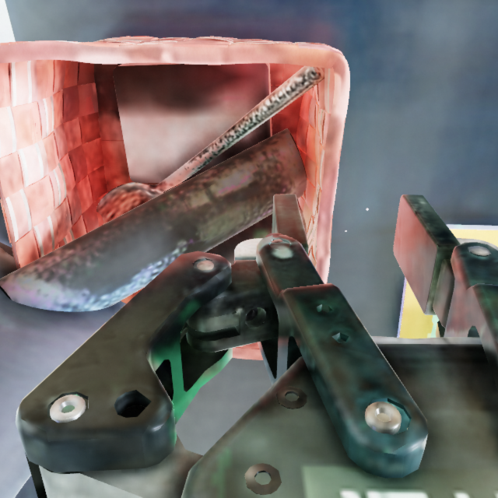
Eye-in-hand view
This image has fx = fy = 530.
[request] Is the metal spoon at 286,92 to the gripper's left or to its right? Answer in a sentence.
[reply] For alignment with the metal spoon at 286,92, the direction of travel is left.
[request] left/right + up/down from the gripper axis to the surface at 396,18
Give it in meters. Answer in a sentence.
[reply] Aligning the claw with the surface at 396,18 in the gripper frame takes 0.038 m to the right and 0.052 m up.
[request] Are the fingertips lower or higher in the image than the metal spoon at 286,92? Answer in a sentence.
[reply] In the image, the fingertips appear lower than the metal spoon at 286,92.
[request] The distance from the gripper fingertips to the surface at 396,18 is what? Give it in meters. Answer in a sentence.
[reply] The surface at 396,18 lies roughly 0.128 m from the fingertips.
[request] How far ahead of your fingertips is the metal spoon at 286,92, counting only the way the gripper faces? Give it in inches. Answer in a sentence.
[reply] In the pointing direction, the distance still to close between the jaws and the metal spoon at 286,92 is 2.5 in.
